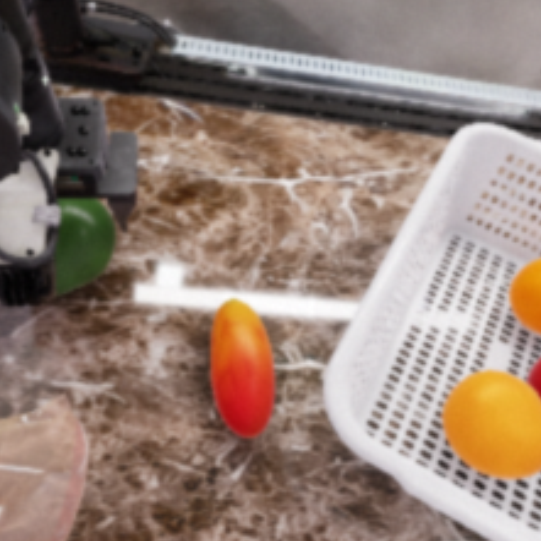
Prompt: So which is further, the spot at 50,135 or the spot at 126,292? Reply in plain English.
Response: The spot at 126,292 lies farther out.

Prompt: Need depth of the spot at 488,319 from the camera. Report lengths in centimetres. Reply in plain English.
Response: About 42.2 centimetres.

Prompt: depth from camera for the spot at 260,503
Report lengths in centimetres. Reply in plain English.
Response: The spot at 260,503 sits about 31.3 centimetres away.

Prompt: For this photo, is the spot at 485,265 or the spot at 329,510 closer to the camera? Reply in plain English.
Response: Closer: the spot at 329,510

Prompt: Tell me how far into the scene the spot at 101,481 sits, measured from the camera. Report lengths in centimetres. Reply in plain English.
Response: It's roughly 31.3 centimetres from the lens.

